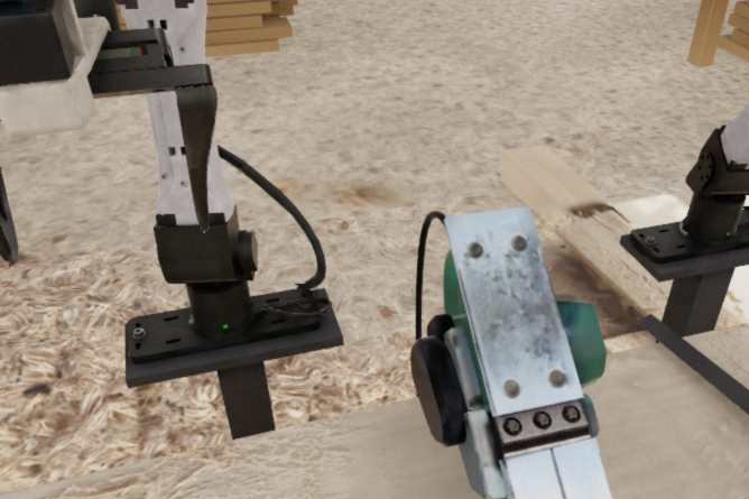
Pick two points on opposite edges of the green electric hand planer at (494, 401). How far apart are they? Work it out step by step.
True span ≈ 15.1 cm
Edge pixels: (426, 420), (603, 373)
Span in pixels = √((603 - 426)² + (420 - 373)²) = 183 px
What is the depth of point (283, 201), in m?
0.747
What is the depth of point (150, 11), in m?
0.576
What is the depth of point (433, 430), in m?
0.559
